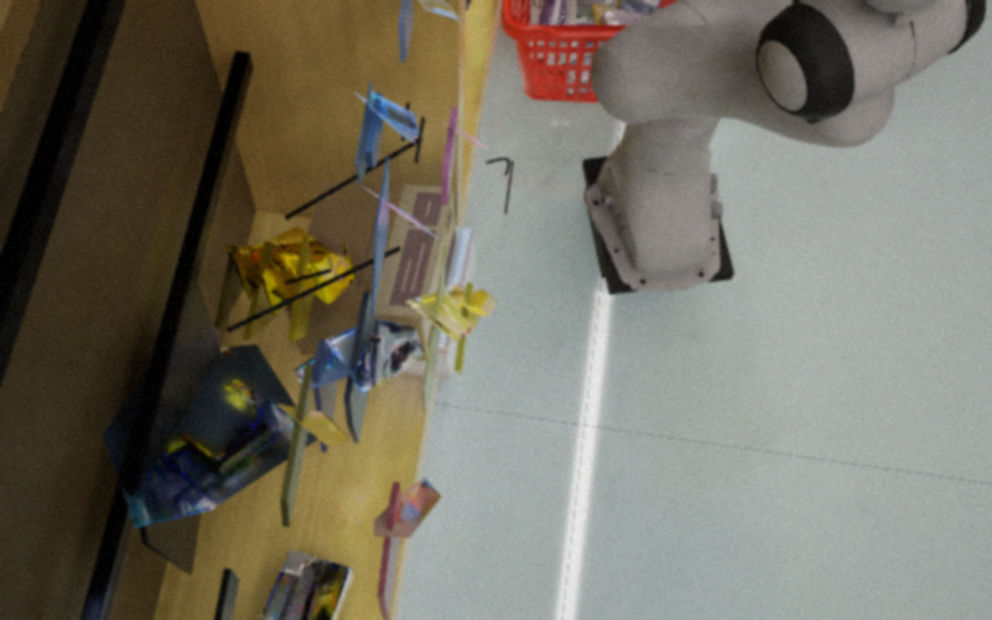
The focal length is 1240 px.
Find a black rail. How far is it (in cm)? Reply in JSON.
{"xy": [87, 41], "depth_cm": 90.6}
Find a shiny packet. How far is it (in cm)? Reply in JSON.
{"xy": [374, 347], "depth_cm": 125.8}
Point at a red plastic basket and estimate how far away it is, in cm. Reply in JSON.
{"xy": [533, 72], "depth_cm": 183.4}
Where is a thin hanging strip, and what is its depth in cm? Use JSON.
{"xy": [385, 196], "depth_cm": 112.8}
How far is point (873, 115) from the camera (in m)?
1.175
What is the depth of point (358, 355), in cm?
120.0
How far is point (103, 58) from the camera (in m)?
0.925
